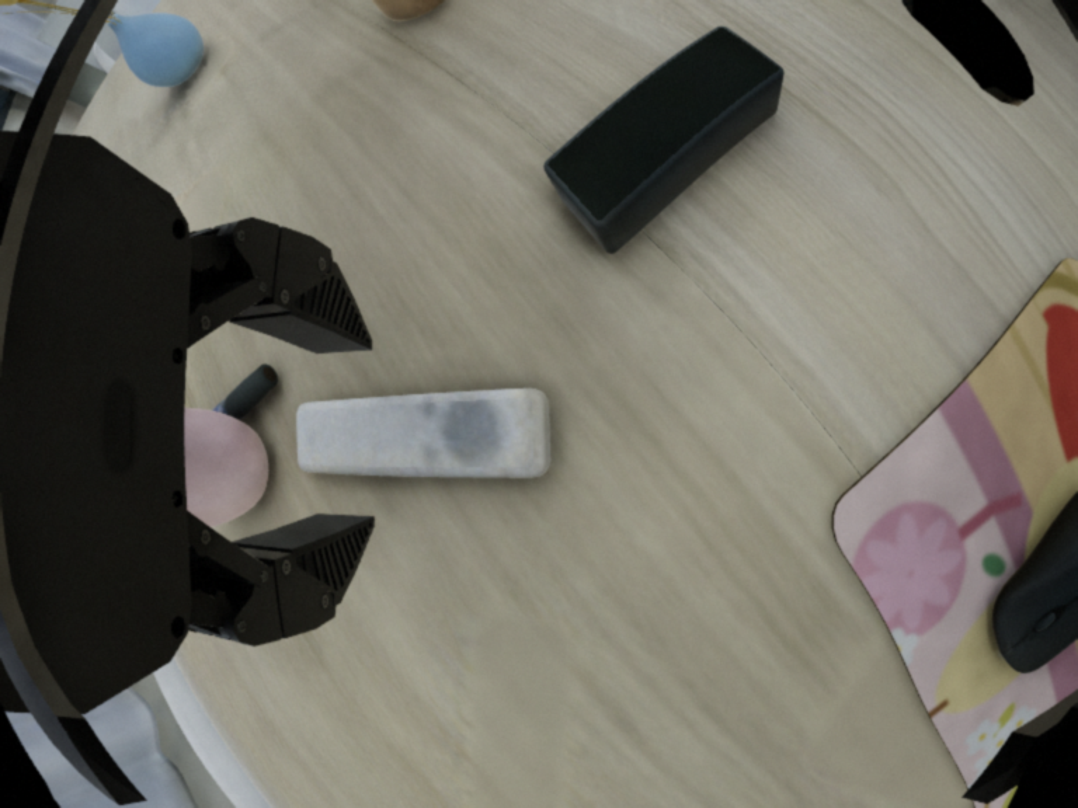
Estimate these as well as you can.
grip width for the white rectangular bar at pixel (476, 449) = 38 millimetres
camera-nearest of the black rectangular block at pixel (688, 140) and the blue vase at pixel (166, 63) = the black rectangular block
range to the white rectangular bar at pixel (476, 449) = 215 millimetres
